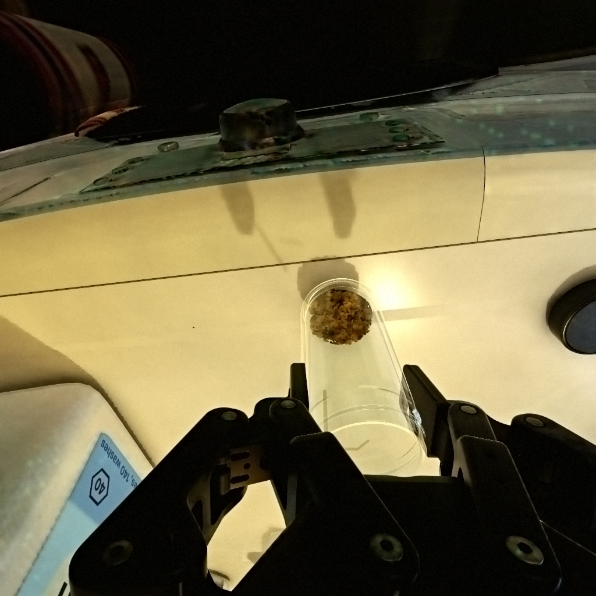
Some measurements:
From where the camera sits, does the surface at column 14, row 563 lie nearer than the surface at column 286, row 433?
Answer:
no
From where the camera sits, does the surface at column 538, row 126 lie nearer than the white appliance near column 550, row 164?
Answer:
no
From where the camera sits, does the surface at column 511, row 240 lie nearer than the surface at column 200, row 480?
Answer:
no
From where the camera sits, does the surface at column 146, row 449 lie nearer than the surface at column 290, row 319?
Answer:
no
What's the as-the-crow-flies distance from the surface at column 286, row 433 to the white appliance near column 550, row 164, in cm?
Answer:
19.2
